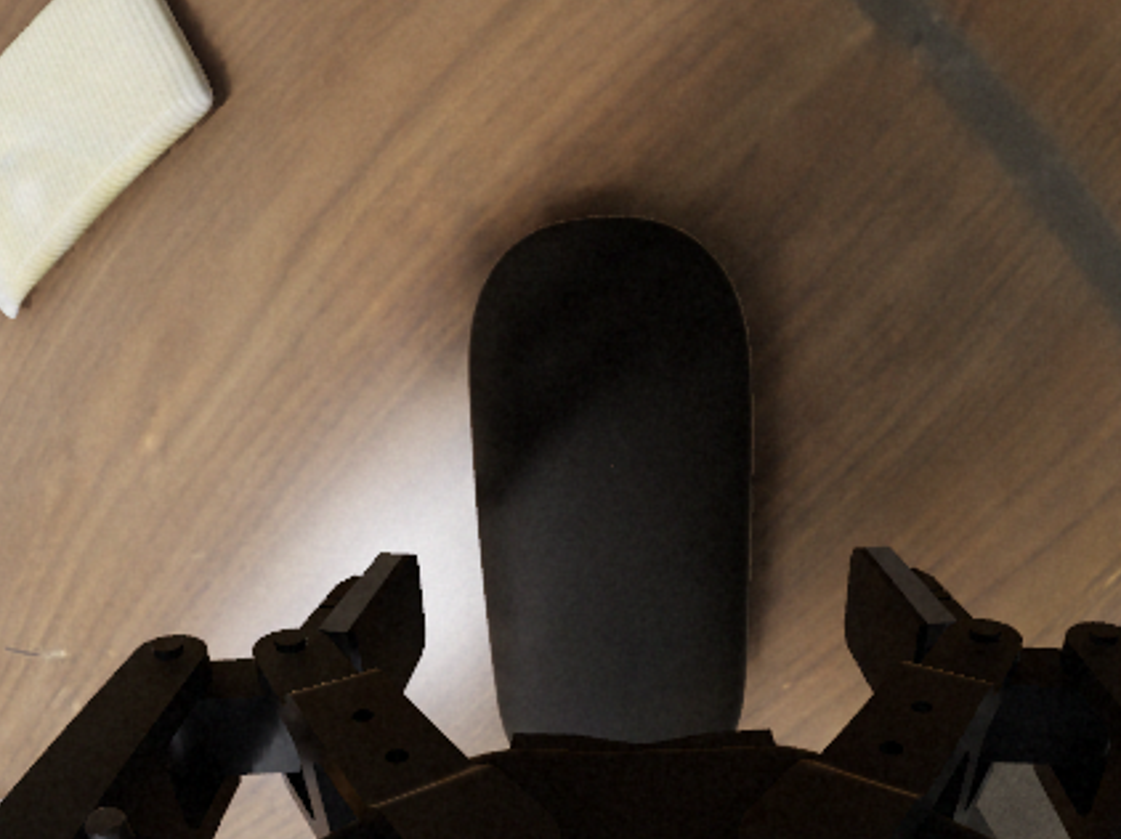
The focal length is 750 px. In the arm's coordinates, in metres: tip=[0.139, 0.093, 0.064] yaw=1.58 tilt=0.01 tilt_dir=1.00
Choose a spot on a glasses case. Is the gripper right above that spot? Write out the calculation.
Glasses case: pixel (580, 550)
Going straight down, the gripper lands at: (632, 542)
Offset right in the picture ~ -0.012 m
Offset up in the picture ~ -0.002 m
Picture right, in the arm's axes = (cos(yaw), sin(yaw)) = (cos(1.58), sin(1.58)) = (-0.009, 1.000)
Picture up, in the arm's axes = (-sin(yaw), cos(yaw)) = (-1.000, -0.009)
Move = offset right * picture right + offset up * picture up = -0.012 * (-0.009, 1.000) + (-0.002) * (-1.000, -0.009) = (0.002, -0.012) m
New position = tip + move = (0.139, 0.093) + (0.002, -0.012) = (0.141, 0.081) m
Distance to move = sqrt(0.002**2 + (-0.012)**2) = 0.012 m
Lined up (within 0.02 m)? 0.012 < 0.02, so yes
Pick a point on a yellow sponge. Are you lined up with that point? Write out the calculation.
Yellow sponge: pixel (38, 189)
Going straight down, the gripper lands at: (632, 542)
Offset right in the picture ~ -0.180 m
Offset up in the picture ~ 0.097 m
Picture right, in the arm's axes = (cos(yaw), sin(yaw)) = (cos(1.58), sin(1.58)) = (-0.009, 1.000)
Picture up, in the arm's axes = (-sin(yaw), cos(yaw)) = (-1.000, -0.009)
Move = offset right * picture right + offset up * picture up = -0.180 * (-0.009, 1.000) + 0.097 * (-1.000, -0.009) = (-0.095, -0.181) m
New position = tip + move = (0.139, 0.093) + (-0.095, -0.181) = (0.044, -0.088) m
Distance to move = sqrt((-0.095)**2 + (-0.181)**2) = 0.204 m
Lined up (within 0.02 m)? 0.204 >= 0.02, so no
